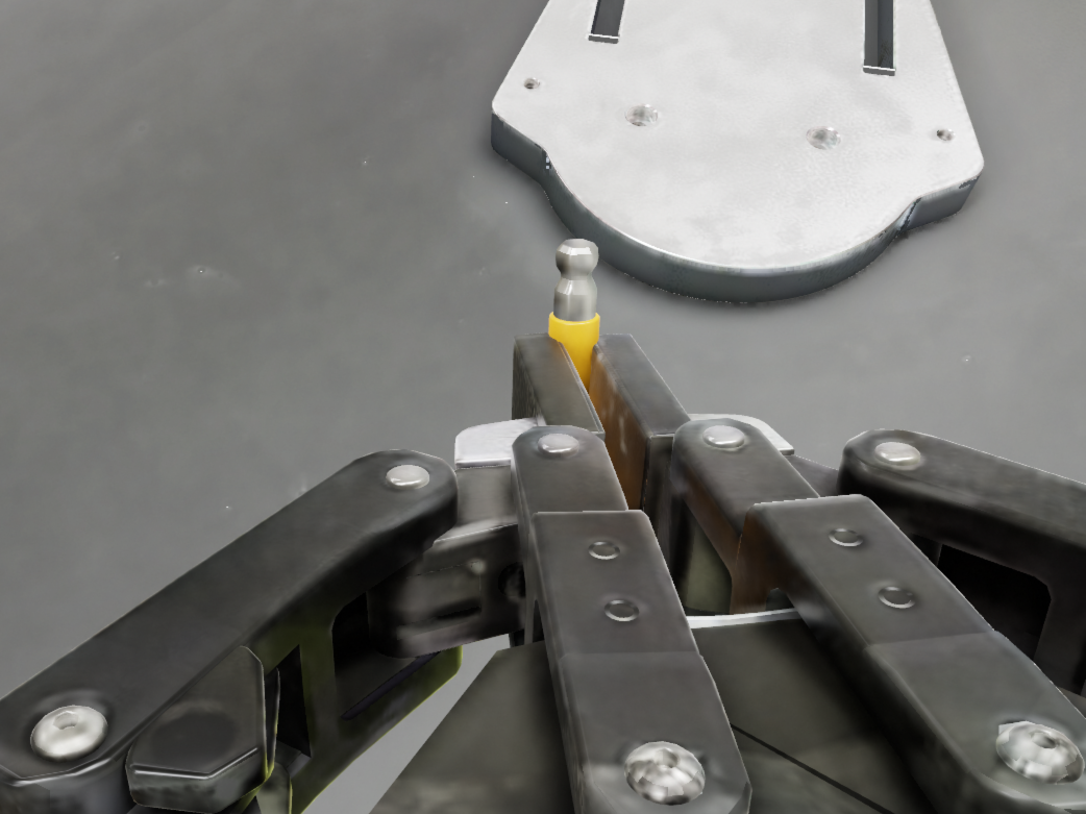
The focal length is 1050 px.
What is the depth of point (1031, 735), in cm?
7.1
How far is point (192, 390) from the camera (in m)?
0.38
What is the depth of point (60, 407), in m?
0.38
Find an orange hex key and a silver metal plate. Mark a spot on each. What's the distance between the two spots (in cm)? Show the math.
Orange hex key: at (574, 297), depth ≈ 15.6 cm
Silver metal plate: at (801, 151), depth ≈ 40.4 cm
Difference across the image ≈ 15.1 cm
Depth difference = 40.4 - 15.6 = 24.8 cm
Distance = sqrt(difference across the image^2 + depth difference^2) = sqrt(15.1^2 + 24.8^2) = 29.0 cm
